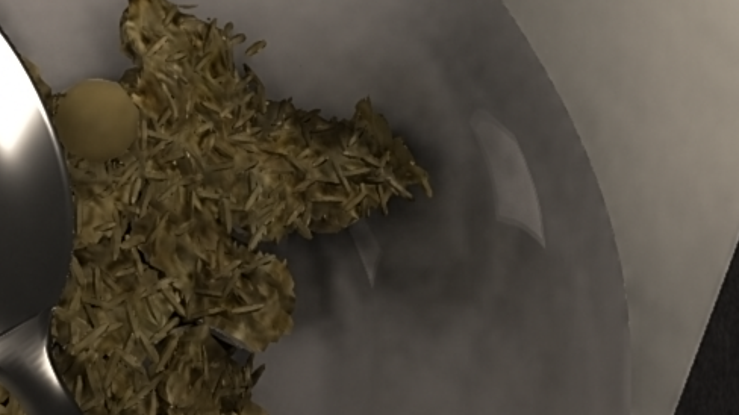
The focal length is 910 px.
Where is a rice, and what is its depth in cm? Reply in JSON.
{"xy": [158, 224], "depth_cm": 16.4}
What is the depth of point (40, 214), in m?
0.139
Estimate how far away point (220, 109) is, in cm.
17.5
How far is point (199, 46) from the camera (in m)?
0.175
